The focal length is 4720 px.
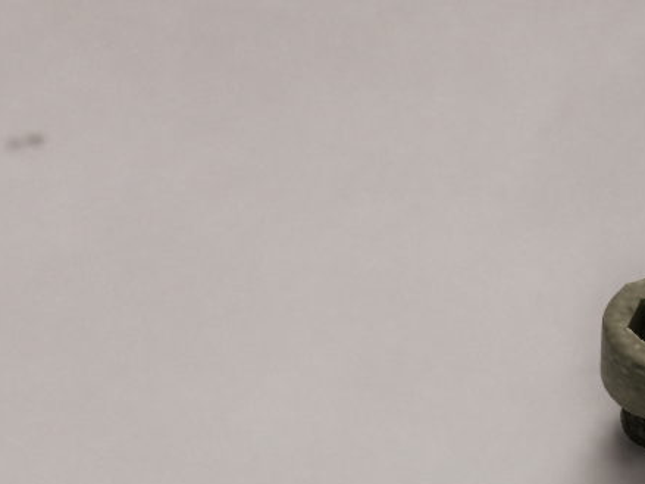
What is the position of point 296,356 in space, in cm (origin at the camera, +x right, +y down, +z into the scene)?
(-0.3, 1.2, 48.0)

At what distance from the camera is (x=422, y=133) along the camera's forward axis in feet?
1.641

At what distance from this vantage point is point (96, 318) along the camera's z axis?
485 millimetres

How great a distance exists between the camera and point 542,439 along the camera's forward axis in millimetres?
471

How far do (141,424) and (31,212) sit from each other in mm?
32

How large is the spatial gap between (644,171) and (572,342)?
0.025 m

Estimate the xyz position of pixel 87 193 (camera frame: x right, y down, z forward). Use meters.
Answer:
(-0.025, -0.005, 0.497)

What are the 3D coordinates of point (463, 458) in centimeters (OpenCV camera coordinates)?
(1.4, 2.2, 47.0)

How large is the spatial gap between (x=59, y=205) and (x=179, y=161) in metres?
0.014

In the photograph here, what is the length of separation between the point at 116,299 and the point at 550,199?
0.153ft

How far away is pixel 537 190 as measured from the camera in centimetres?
49.4

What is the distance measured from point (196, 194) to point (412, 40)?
3.2 cm

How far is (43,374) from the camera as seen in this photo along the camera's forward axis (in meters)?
0.480

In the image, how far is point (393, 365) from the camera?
1.571ft

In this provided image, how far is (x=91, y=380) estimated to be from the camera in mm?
479

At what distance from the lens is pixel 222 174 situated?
1.632 ft

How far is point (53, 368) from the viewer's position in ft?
1.577
